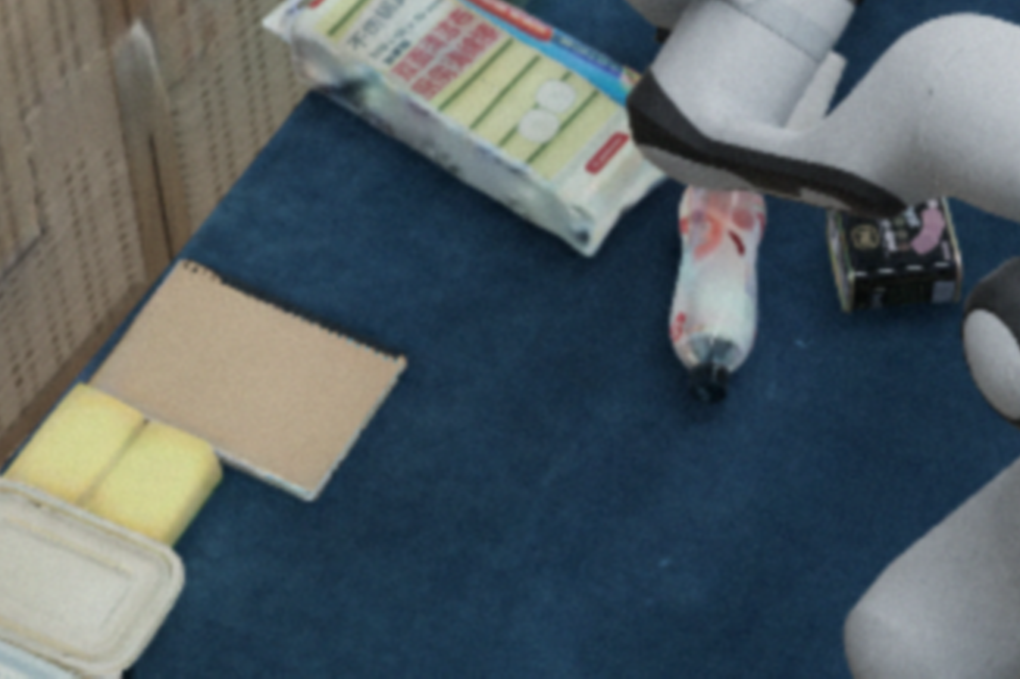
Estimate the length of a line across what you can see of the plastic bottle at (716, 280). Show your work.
Actual size ≈ 6.2 cm
Endpoints: (679, 277), (757, 284)
Size in the image = √((757 - 679)² + (284 - 277)²) = 78 px
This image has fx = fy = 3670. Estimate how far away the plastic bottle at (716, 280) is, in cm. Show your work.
Depth = focal length · actual size / size in the image = 3670 · 6.2 / 78 = 291.7 cm
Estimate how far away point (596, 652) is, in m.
2.75
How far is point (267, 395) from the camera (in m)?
2.87
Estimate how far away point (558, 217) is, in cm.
297.2
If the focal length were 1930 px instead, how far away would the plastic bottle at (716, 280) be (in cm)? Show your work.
Depth = focal length · actual size / size in the image = 1930 · 6.2 / 78 = 153.4 cm
